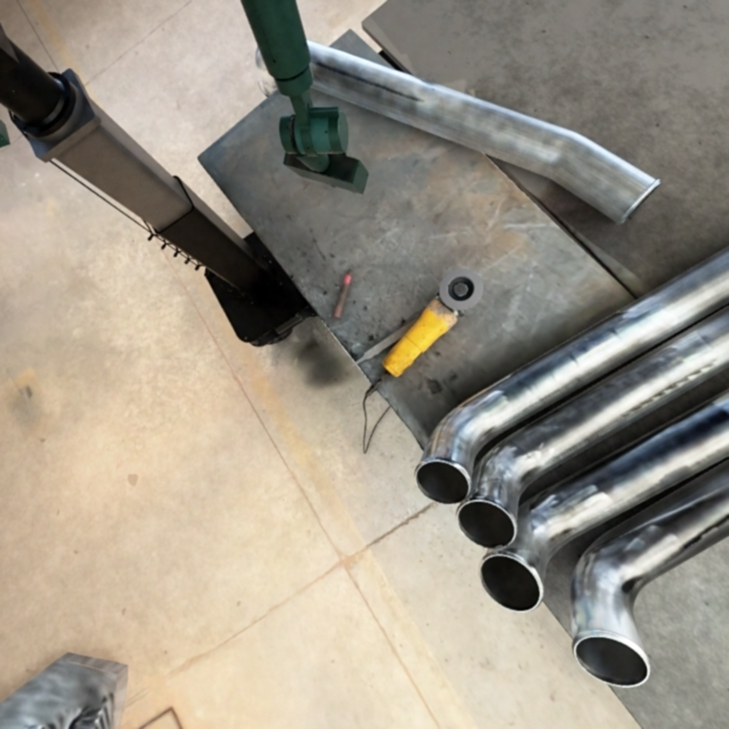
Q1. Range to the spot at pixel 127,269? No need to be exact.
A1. Around 218cm.

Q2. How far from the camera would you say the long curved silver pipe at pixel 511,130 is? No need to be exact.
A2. The long curved silver pipe at pixel 511,130 sits about 81cm away.

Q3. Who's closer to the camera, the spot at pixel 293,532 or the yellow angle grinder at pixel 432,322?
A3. The yellow angle grinder at pixel 432,322, I think.

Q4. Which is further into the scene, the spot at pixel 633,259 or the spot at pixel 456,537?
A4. The more distant is the spot at pixel 456,537.

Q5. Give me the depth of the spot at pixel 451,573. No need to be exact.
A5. About 164cm.

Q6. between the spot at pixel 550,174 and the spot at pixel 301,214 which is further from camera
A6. It's the spot at pixel 301,214.

